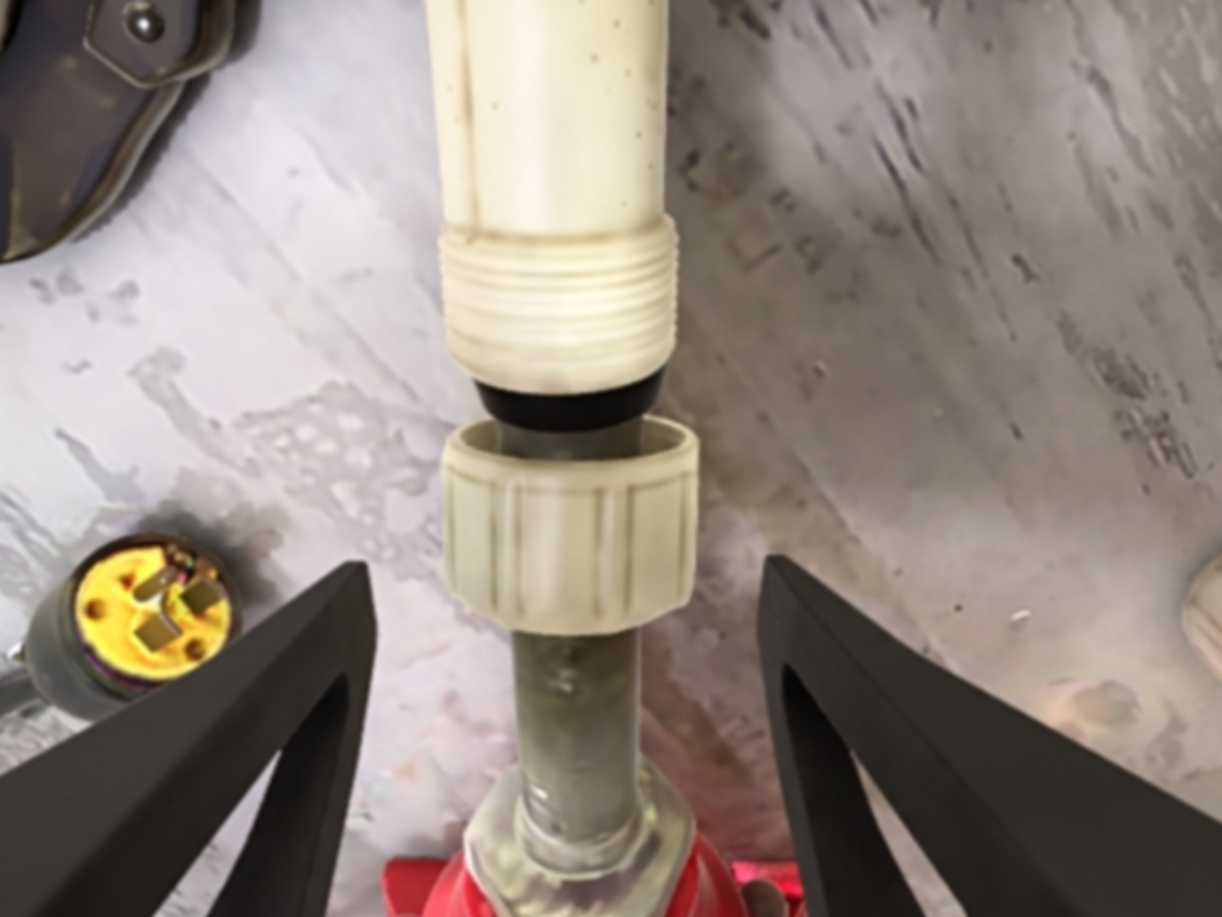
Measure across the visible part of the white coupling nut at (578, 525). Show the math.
Actual size ~ 3.7 cm
Edge pixels: (442, 527), (694, 524)
Size in pixels = sqrt((694 - 442)**2 + (527 - 524)**2) = 252 px
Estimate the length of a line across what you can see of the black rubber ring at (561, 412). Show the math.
Actual size ~ 2.4 cm
Edge pixels: (484, 410), (661, 391)
Size in pixels = sqrt((661 - 484)**2 + (410 - 391)**2) = 178 px
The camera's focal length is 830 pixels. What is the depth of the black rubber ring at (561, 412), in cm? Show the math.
Depth = focal length * actual size / size in pixels = 830 * 2.4 / 178 = 11.2 cm
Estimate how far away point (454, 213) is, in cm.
9.7
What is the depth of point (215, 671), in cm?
7.8
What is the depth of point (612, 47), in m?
0.088
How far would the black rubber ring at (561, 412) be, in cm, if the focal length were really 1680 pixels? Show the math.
Depth = focal length * actual size / size in pixels = 1680 * 2.4 / 178 = 22.7 cm
